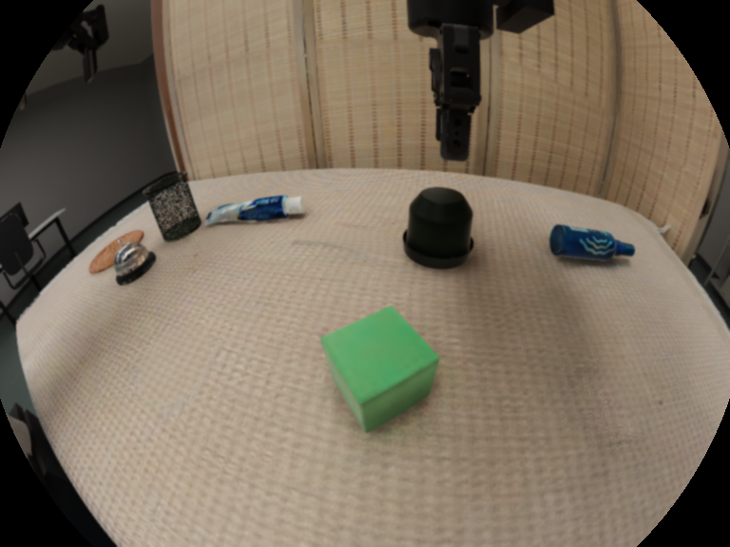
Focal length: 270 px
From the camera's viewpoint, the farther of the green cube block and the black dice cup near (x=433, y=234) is the black dice cup.
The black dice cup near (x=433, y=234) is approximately 6.9cm in width.
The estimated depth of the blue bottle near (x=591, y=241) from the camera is 24.8cm.
